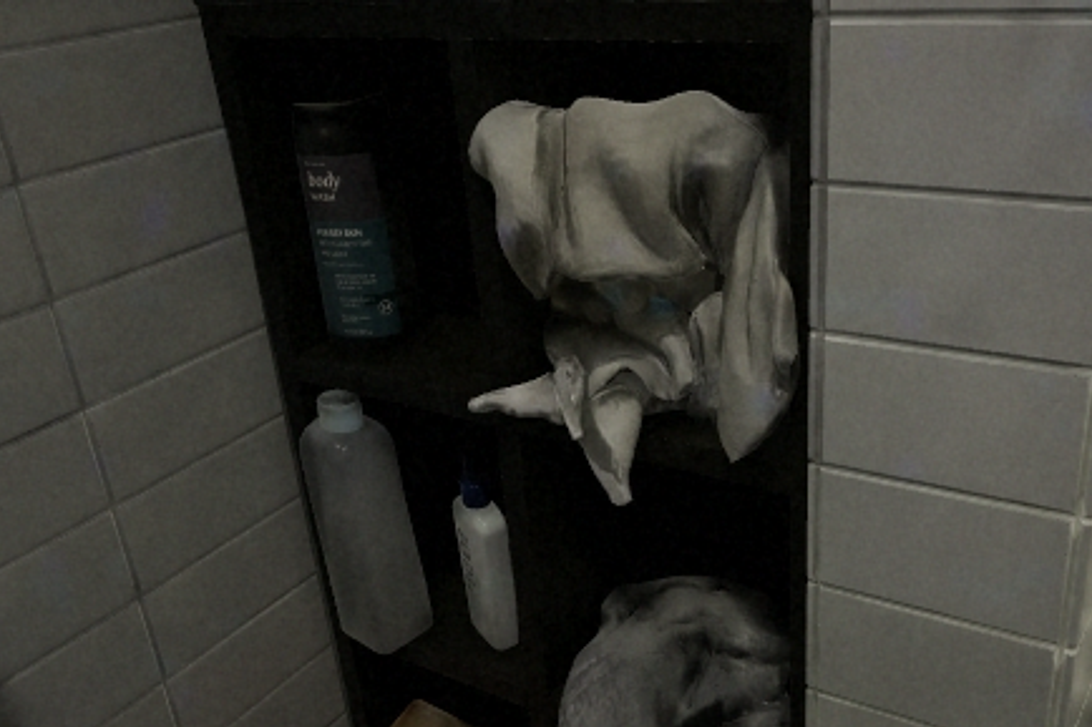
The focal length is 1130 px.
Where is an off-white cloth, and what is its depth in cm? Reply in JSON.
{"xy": [615, 232], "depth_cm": 60.6}
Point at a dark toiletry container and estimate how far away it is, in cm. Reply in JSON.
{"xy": [383, 275], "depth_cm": 80.7}
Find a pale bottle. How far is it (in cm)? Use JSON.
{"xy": [371, 506], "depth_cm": 84.5}
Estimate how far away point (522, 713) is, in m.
1.186
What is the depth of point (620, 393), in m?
0.663
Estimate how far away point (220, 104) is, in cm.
77.3
